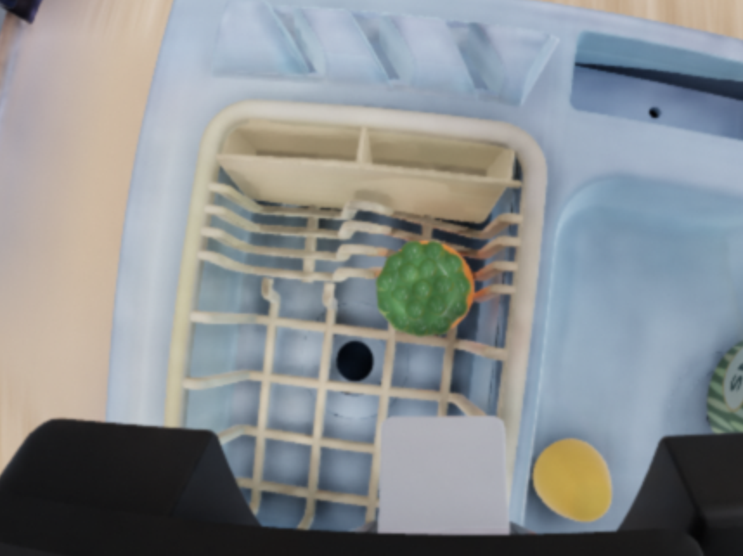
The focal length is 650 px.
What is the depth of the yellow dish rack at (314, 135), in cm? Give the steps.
Real size ≈ 12.8 cm
Edges: (175, 299), (529, 339)
Size in the image = √((529 − 175)² + (339 − 299)²) = 356 px
Depth = focal length × real size ÷ size in the image = 650 × 12.8 ÷ 356 = 23.4 cm
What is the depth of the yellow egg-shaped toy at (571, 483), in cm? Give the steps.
Real size ≈ 3.1 cm
Edges: (549, 507), (600, 455)
Size in the image = √((600 − 549)² + (507 − 455)²) = 73 px
Depth = focal length × real size ÷ size in the image = 650 × 3.1 ÷ 73 = 27.6 cm
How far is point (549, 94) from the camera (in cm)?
23.3
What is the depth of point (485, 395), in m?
0.24
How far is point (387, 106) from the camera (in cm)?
23.1
